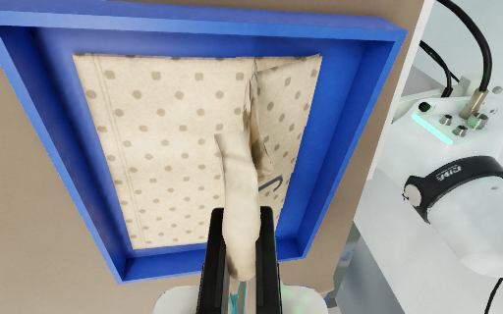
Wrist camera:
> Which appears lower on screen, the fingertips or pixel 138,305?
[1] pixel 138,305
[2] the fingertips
1
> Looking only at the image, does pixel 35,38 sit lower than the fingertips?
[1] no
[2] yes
1
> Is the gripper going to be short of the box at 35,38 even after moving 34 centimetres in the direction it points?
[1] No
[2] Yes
1
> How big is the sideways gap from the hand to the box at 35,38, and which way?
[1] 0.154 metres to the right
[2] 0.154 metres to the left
2
